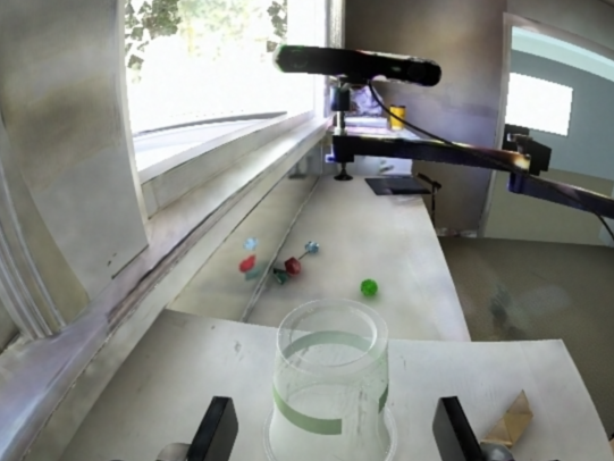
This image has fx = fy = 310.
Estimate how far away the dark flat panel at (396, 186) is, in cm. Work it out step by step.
Actual size ≈ 25.0 cm
Edges: (369, 186), (424, 186)
Size in pixels = 424 − 369 = 55 px
Distance from the camera = focal length × actual size / size in pixels = 310 × 25.0 / 55 = 140.9 cm
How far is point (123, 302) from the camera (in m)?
0.203
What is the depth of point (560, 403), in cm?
18.9
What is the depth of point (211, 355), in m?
0.251
